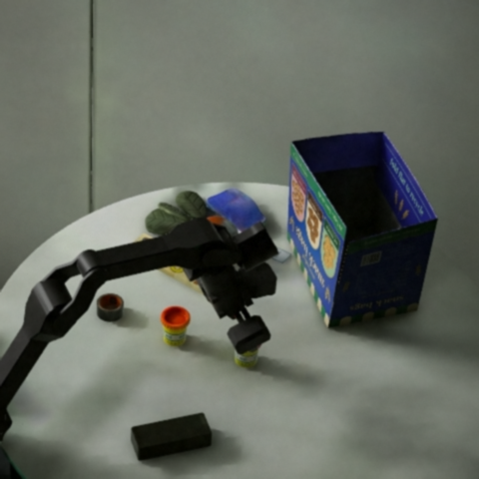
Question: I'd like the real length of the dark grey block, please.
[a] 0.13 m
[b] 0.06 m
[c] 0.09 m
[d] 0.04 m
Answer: [a]

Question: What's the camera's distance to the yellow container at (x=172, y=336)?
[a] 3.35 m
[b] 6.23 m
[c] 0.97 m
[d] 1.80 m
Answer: [a]

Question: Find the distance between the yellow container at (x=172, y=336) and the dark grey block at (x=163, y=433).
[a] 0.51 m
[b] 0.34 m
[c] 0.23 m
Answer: [c]

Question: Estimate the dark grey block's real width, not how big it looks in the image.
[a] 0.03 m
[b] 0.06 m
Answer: [b]

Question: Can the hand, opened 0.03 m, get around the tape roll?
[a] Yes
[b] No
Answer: [b]

